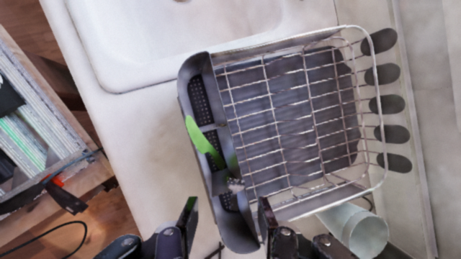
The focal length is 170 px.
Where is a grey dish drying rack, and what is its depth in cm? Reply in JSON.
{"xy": [266, 112], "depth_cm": 37.6}
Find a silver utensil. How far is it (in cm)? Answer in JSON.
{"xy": [232, 185], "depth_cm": 24.3}
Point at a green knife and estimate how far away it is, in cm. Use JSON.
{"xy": [197, 140], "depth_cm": 22.4}
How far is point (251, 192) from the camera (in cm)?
38.1
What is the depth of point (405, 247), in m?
0.459
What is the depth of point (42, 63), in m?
0.433
